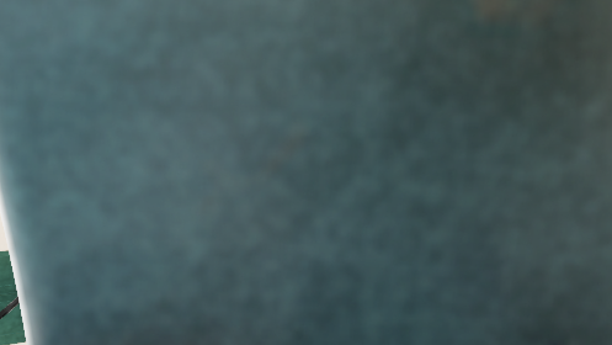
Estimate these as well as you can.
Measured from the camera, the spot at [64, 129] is 69 mm away.
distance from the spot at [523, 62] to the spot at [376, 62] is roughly 14 mm
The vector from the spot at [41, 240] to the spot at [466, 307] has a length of 42 mm.
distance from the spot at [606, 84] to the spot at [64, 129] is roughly 52 mm
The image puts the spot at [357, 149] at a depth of 63 mm.
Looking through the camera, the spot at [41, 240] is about 72 mm away.
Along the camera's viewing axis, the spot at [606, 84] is 57 mm out.
